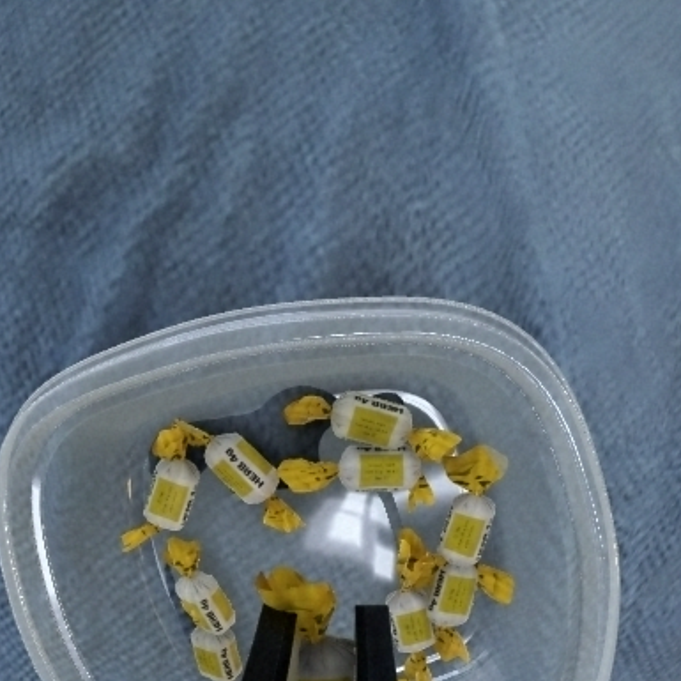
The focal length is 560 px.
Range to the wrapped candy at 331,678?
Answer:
~96 millimeters.
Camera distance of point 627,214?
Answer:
~183 millimeters.
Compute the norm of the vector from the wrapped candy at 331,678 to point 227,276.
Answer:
~129 millimeters.
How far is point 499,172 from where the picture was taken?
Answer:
~180 millimeters.
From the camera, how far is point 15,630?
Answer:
~193 millimeters.
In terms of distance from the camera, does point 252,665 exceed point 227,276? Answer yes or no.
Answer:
No.
